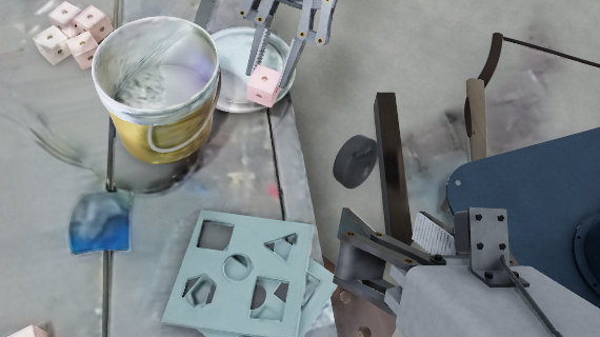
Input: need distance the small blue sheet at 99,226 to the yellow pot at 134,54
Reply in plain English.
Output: distance from the small blue sheet at 99,226 to the yellow pot at 134,54 is roughly 18.9 centimeters
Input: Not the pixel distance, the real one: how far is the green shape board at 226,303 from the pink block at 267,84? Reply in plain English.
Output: The estimated distance from the pink block at 267,84 to the green shape board at 226,303 is 22.3 centimeters.
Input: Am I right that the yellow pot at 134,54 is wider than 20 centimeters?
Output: no
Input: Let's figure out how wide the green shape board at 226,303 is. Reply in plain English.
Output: From the image, the width of the green shape board at 226,303 is estimated at 12.4 centimeters.
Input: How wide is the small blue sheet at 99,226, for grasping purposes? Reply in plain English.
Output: From the image, the width of the small blue sheet at 99,226 is estimated at 6.1 centimeters.
